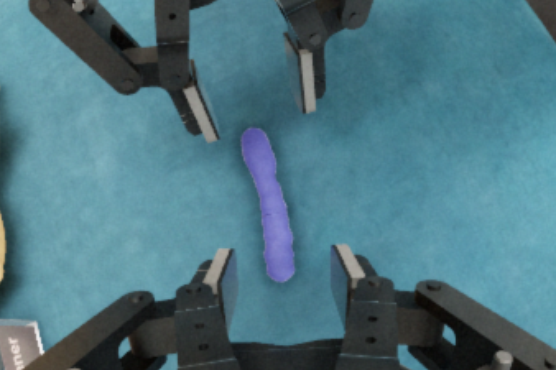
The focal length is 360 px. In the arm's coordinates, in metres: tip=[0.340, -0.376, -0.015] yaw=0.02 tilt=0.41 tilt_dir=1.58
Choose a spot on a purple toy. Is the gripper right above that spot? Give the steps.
Purple toy: at (252, 147)
Where the gripper would land: (283, 271)
Offset right in the image ≈ -0.016 m
Offset up in the image ≈ 0.076 m
Image right, in the arm's axes = (cos(yaw), sin(yaw)) = (cos(0.02), sin(0.02)) = (1.000, 0.020)
Image up, in the arm's axes = (-sin(yaw), cos(yaw)) = (-0.020, 1.000)
Move = offset right * image right + offset up * image up = -0.016 * (1.000, 0.020) + 0.076 * (-0.020, 1.000) = (-0.018, 0.076) m
Goal = tip + move = (0.340, -0.376) + (-0.018, 0.076) = (0.322, -0.300) m
Distance to move = sqrt((-0.018)^2 + 0.076^2) = 0.078 m
Lined up (within 0.02 m)? 0.078 >= 0.02, so no
